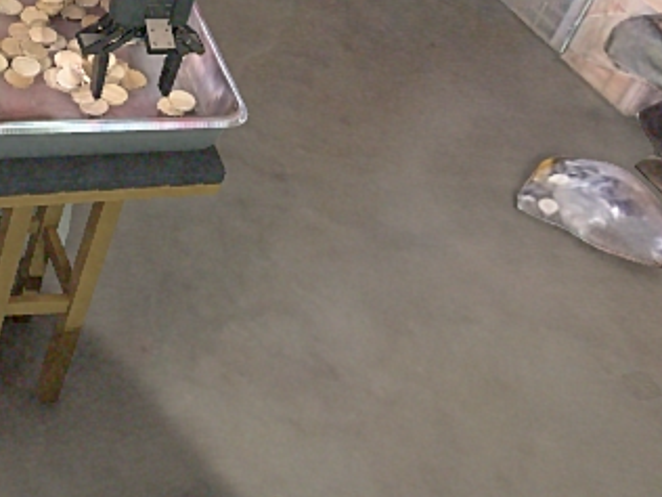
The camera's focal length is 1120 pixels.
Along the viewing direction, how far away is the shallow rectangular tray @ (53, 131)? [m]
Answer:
approximately 1.22 m
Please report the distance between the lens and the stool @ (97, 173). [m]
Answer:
approximately 1.29 m
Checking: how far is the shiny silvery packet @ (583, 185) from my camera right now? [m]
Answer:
approximately 2.67 m
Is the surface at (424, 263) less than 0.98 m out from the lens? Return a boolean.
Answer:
false
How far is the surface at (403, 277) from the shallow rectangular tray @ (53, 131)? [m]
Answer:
approximately 1.18 m
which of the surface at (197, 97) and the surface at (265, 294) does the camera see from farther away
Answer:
the surface at (265, 294)
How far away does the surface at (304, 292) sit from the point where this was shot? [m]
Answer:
approximately 2.14 m
